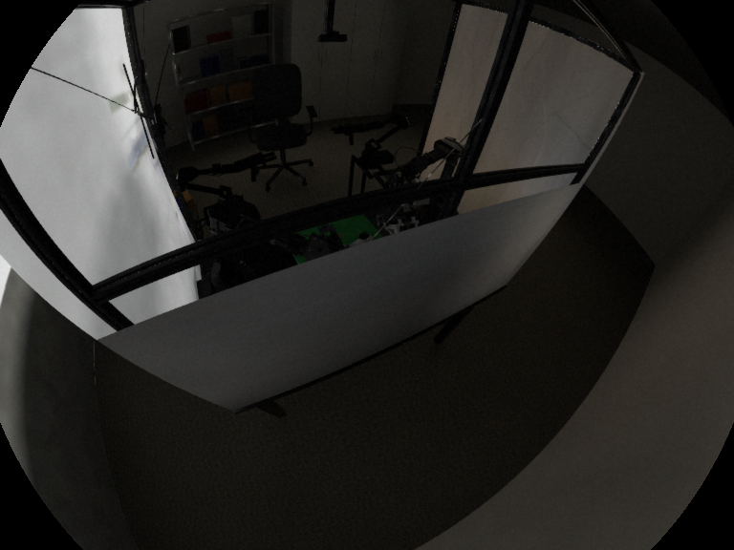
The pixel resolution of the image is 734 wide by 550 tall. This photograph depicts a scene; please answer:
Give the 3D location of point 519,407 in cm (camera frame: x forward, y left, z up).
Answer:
(150.6, -104.0, -90.3)

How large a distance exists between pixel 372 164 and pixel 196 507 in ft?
7.573

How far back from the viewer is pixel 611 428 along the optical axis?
89.8cm

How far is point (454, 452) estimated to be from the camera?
1.329 metres

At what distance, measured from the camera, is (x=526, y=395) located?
155.5cm

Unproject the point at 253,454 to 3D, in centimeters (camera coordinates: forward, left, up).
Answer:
(120.9, 63.6, -100.6)

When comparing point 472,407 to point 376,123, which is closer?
point 376,123

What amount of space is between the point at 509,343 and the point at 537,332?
321mm

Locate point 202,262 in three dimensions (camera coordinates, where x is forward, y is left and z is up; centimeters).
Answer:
(28.5, 19.7, 1.5)

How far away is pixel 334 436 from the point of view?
1338mm

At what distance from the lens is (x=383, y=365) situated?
1622 mm

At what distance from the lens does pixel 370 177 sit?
147.7 cm

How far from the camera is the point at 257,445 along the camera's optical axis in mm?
1242

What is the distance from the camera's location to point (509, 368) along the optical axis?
167.3cm

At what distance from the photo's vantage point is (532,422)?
1.441 metres

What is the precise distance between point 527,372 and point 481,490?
35.17 inches

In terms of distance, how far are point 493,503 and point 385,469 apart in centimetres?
69.8

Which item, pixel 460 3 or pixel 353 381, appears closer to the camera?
pixel 460 3

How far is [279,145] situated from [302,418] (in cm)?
211.8

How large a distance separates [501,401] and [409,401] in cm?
64.5

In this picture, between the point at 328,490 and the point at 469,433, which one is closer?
the point at 328,490

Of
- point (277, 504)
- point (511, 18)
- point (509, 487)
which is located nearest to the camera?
point (511, 18)

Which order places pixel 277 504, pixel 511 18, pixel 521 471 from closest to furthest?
pixel 511 18, pixel 277 504, pixel 521 471
